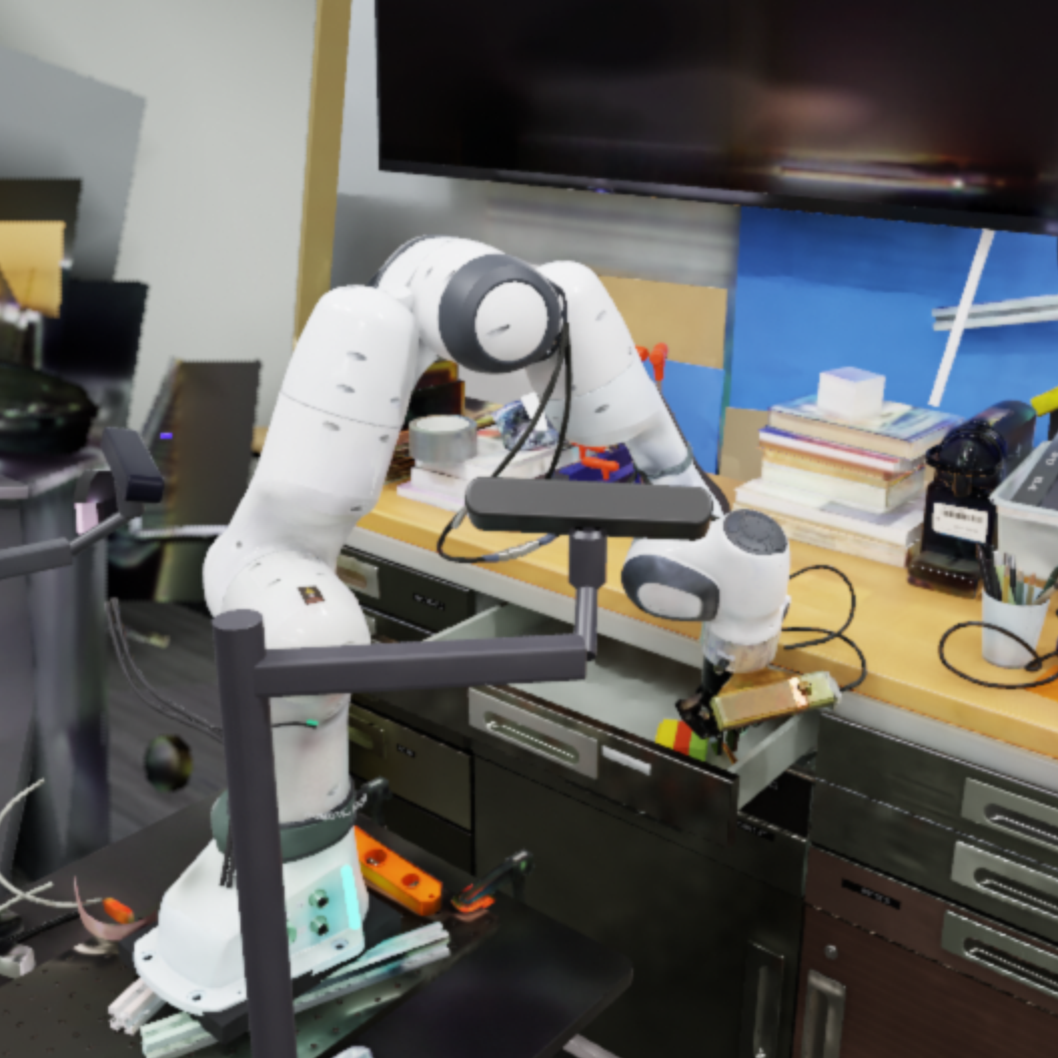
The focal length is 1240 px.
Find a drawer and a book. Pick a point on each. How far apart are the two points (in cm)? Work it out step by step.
Drawer: at (908, 908), depth ≈ 147.9 cm
Book: at (786, 443), depth ≈ 183.4 cm
Offset in the image plane ≈ 58.0 cm
Depth offset = 183.4 − 147.9 = 35.5 cm
Total distance = √(offset in the image plane² + depth offset²) = √(58.0² + 35.5²) = 68.0 cm
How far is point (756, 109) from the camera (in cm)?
204.7
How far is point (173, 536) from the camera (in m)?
2.089
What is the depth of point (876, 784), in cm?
146.1
